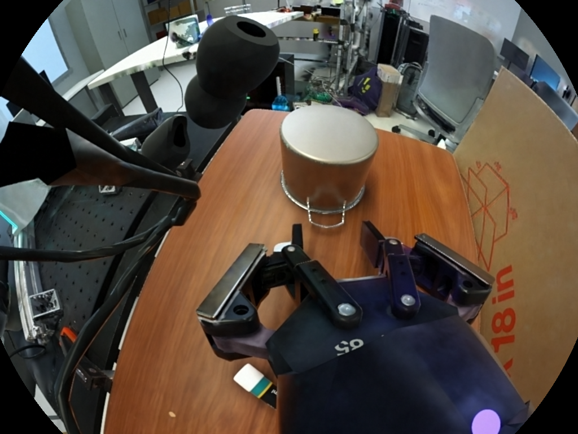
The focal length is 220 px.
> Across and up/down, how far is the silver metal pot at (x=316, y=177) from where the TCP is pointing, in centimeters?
Shift 1.1 centimetres to the left and 4.0 centimetres up.
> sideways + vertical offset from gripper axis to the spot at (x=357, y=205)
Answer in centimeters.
Translate 3.7 centimetres to the right and 0.5 centimetres up.
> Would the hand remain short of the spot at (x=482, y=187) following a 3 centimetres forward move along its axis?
yes
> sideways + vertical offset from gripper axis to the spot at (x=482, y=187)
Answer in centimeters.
Needs 21.4 centimetres to the right and 3.7 centimetres up to point at the spot at (x=482, y=187).
